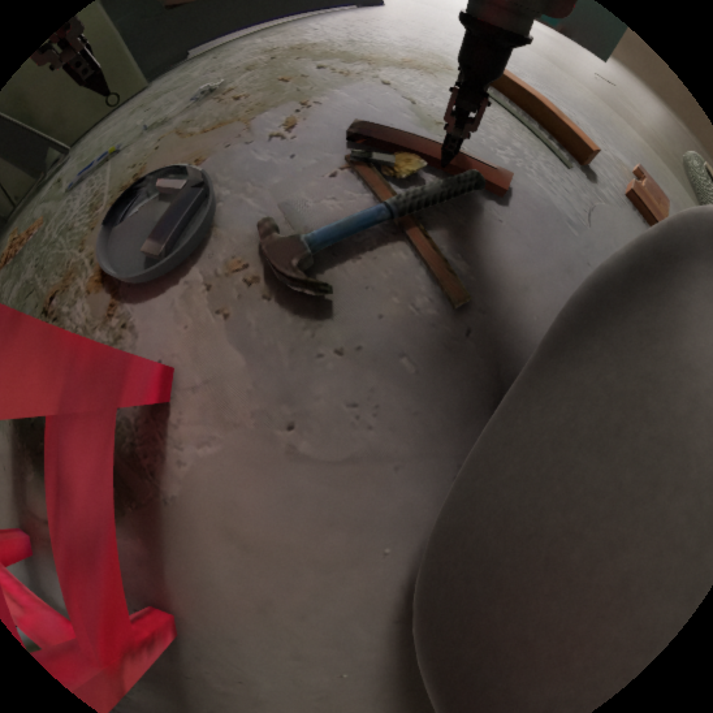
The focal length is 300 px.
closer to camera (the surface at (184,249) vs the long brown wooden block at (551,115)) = surface at (184,249)
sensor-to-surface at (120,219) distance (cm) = 29
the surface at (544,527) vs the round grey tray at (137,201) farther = round grey tray at (137,201)
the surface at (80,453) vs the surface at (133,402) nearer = surface at (80,453)
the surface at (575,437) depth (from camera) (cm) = 10
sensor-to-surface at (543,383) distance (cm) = 16
